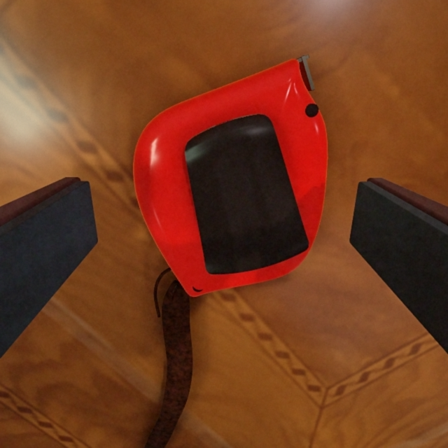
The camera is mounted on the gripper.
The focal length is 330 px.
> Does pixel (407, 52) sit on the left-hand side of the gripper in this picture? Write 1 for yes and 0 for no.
0
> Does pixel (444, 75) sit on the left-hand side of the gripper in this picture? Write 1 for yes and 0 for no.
0
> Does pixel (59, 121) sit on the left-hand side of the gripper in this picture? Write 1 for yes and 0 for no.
1
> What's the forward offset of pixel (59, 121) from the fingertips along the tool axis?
42 millimetres
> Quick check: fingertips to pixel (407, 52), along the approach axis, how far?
42 millimetres
